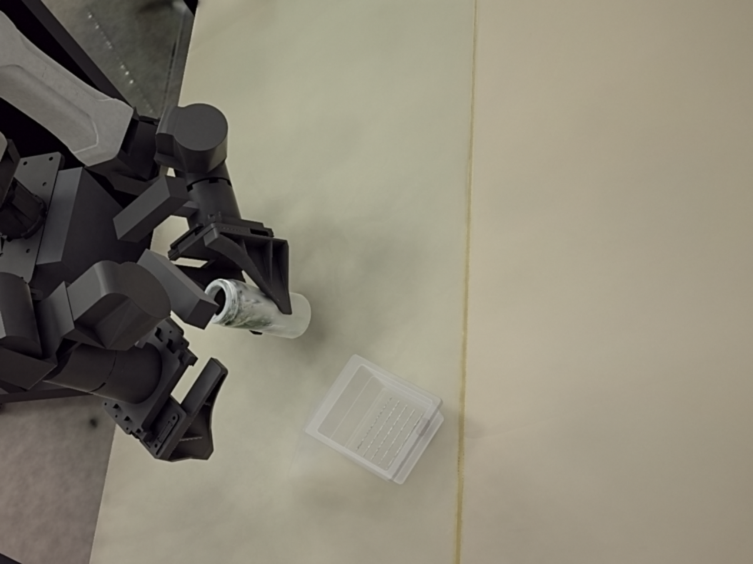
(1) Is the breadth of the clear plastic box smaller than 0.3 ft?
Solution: no
